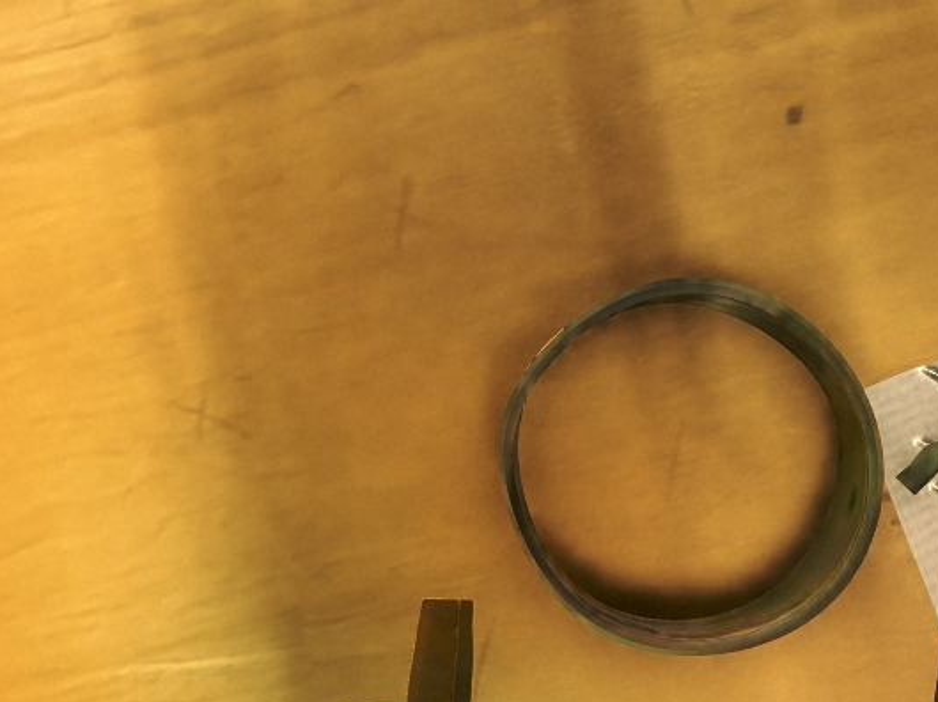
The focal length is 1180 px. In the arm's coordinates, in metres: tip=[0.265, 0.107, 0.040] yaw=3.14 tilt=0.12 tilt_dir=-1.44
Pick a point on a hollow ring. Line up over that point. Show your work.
Hollow ring: pixel (763, 312)
Going straight down, the gripper lands at: (613, 499)
Error right in the picture ≈ 0.027 m
Error up in the picture ≈ 0.046 m
Picture right, in the arm's axes = (cos(yaw), sin(yaw)) = (cos(3.14), sin(3.14)) = (-1.000, 0.002)
Picture up, in the arm's axes = (-sin(yaw), cos(yaw)) = (-0.002, -1.000)
Move = error right × picture right + error up × picture up = 0.027 × (-1.000, 0.002) + 0.046 × (-0.002, -1.000) = (-0.027, -0.046) m
Target = tip + move = (0.265, 0.107) + (-0.027, -0.046) = (0.238, 0.061) m
Length of the move = √((-0.027)² + (-0.046)²) = 0.053 m
Lined up already (within 0.02 m)? 0.053 ≥ 0.02, so no
